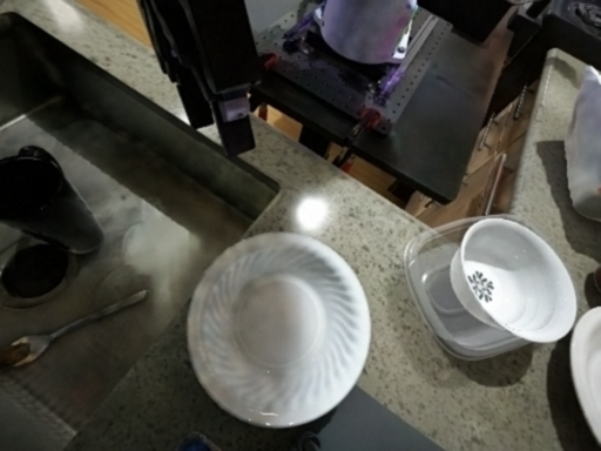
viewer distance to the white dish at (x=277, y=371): 0.282 m
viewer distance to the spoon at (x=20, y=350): 0.367 m
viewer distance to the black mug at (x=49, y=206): 0.313 m
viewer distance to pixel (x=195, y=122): 0.249 m
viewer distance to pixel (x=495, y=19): 0.633 m
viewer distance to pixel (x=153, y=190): 0.512 m
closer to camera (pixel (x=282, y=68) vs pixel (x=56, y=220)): pixel (x=56, y=220)
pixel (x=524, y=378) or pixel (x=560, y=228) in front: pixel (x=524, y=378)
